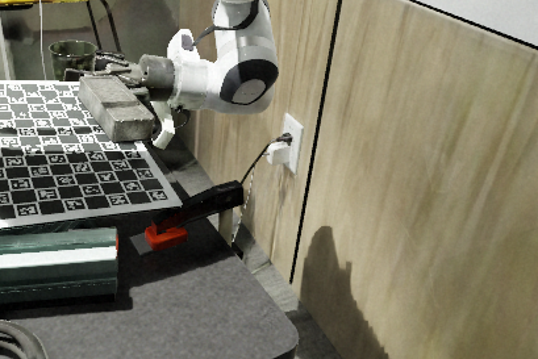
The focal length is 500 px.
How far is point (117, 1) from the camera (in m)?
1.80
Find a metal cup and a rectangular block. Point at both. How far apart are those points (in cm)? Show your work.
Metal cup: at (82, 59), depth ≈ 74.5 cm
Rectangular block: at (125, 107), depth ≈ 59.0 cm
Gap in the image plane ≈ 12.3 cm
Depth gap = 74.5 - 59.0 = 15.5 cm
Distance = √(gap in the image plane² + depth gap²) = √(12.3² + 15.5²) = 19.8 cm
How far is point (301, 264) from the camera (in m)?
1.38
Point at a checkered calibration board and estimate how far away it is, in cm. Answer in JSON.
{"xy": [51, 171], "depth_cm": 48.7}
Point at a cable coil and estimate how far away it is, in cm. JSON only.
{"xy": [32, 347], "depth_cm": 35.9}
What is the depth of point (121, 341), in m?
0.39
